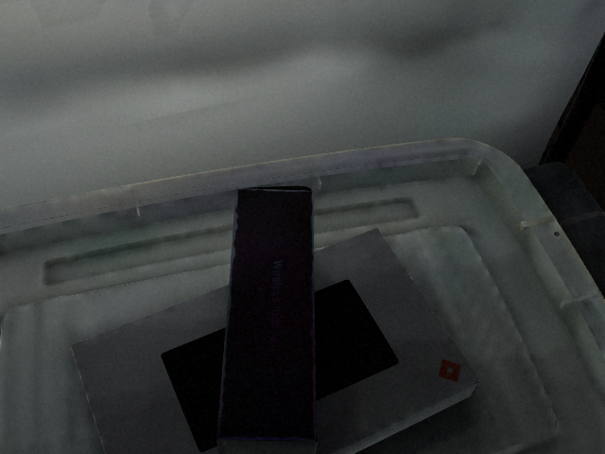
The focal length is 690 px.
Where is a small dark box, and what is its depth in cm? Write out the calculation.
Position in the image: (263, 391)
Edges: (226, 319), (314, 319)
Size in the image = 314 - 226 = 88 px
Actual size ≈ 3.5 cm
Distance = focal length × actual size / size in the image = 690 × 3.5 / 88 = 27.4 cm
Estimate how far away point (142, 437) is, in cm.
30.9
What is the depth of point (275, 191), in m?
0.314
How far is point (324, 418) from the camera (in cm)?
31.9
